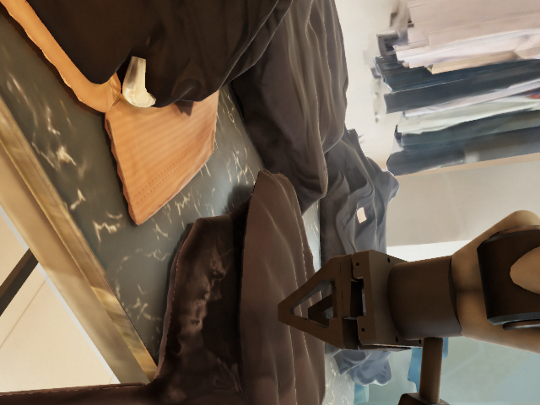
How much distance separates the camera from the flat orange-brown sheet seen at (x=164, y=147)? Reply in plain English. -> 45.6 centimeters or so.
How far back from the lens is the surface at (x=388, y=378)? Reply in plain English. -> Maybe 117.2 centimeters.
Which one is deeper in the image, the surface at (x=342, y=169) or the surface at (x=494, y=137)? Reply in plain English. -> Looks like the surface at (x=494, y=137).
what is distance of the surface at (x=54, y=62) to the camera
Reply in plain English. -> I'd say 34.2 centimeters.
